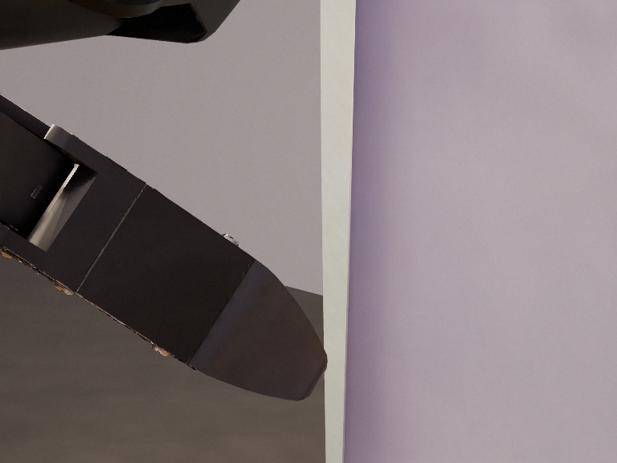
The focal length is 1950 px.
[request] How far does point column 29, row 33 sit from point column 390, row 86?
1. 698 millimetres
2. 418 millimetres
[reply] 1. 698 millimetres
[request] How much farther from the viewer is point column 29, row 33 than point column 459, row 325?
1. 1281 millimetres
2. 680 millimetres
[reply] 2. 680 millimetres
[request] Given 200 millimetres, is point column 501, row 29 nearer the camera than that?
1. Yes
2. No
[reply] 2. No
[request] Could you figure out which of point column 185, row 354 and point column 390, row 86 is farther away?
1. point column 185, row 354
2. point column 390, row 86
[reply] 1. point column 185, row 354
